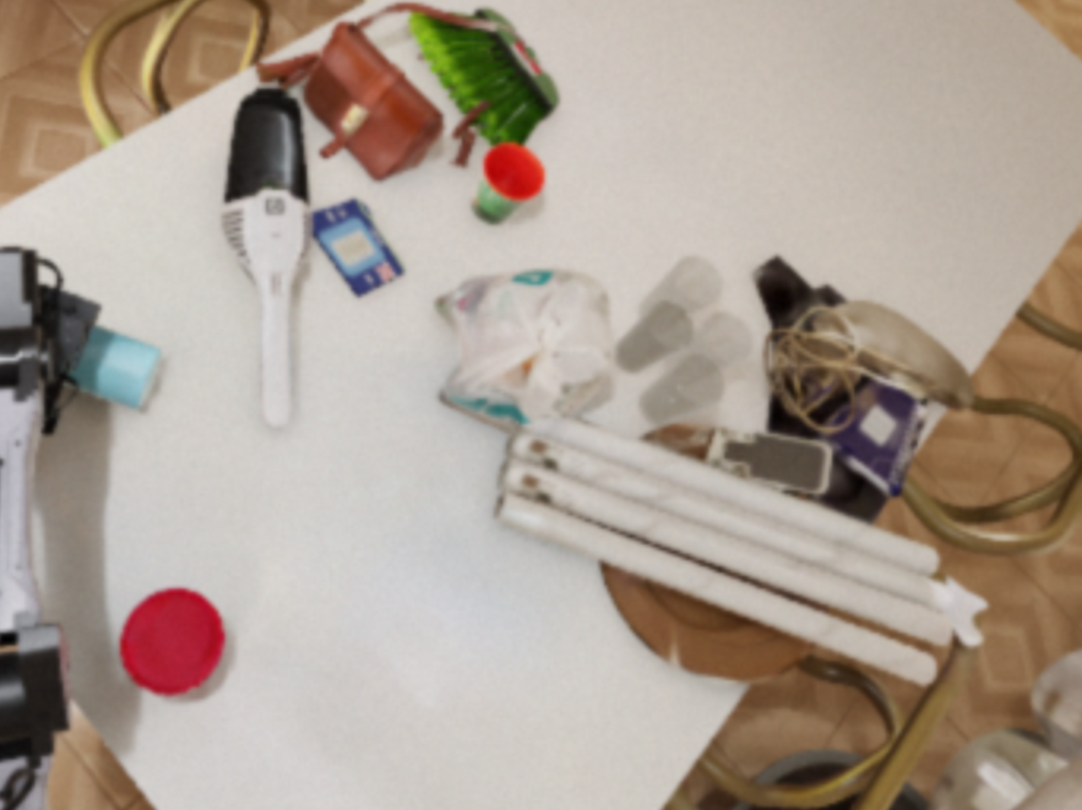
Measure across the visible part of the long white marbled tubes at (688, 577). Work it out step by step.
True size: about 57.1 cm
Opposite edges: (497, 503), (935, 673)
Size in the image = sqrt((935 - 497)^2 + (673 - 503)^2) = 470 px
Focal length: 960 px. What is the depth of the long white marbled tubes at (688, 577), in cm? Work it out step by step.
Distance = focal length * true size / size in the image = 960 * 57.1 / 470 = 116.6 cm
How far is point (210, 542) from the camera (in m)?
1.057
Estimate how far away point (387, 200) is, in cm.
130.0
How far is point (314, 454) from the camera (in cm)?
112.8
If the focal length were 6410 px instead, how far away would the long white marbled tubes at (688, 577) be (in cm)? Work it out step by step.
Distance = focal length * true size / size in the image = 6410 * 57.1 / 470 = 778.7 cm
